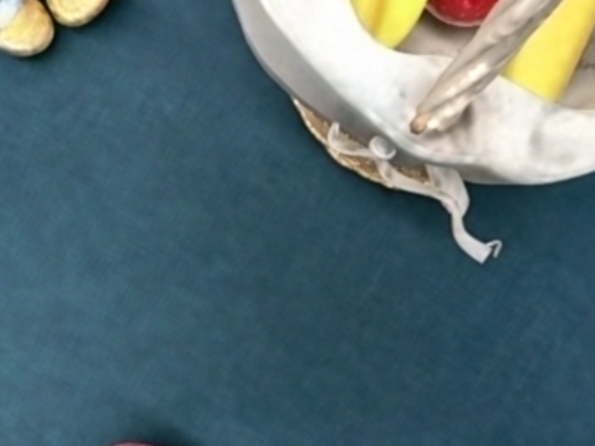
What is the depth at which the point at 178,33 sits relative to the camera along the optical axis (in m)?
0.326

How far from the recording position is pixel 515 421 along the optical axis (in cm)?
31.0

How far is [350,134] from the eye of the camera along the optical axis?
0.232 m

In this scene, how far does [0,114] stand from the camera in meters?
0.308

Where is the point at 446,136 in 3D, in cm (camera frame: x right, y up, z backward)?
(5.1, 2.6, -19.4)

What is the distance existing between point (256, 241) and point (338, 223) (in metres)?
0.051

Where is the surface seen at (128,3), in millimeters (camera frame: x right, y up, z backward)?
(-103, 124, -325)

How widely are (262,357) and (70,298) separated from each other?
0.403 feet

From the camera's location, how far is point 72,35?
0.319m

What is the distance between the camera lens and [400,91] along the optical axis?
19.2cm

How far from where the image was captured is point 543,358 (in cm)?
31.7

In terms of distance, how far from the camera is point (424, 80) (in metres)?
0.194

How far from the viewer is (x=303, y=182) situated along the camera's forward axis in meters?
0.319

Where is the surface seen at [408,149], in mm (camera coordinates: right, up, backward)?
(39, 23, -196)
